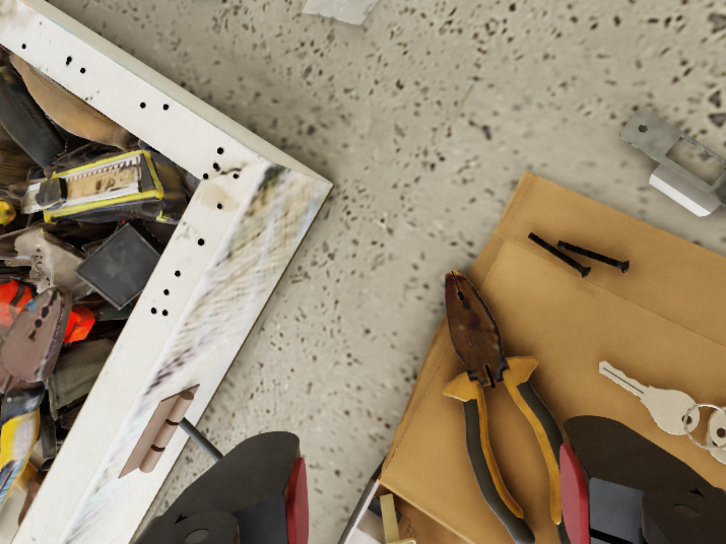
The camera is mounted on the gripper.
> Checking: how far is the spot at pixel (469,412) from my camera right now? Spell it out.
two hundred sixteen millimetres
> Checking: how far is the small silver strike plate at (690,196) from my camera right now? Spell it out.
two hundred one millimetres
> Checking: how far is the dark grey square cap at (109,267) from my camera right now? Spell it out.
two hundred sixty millimetres
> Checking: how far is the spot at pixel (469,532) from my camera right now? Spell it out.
two hundred fourteen millimetres
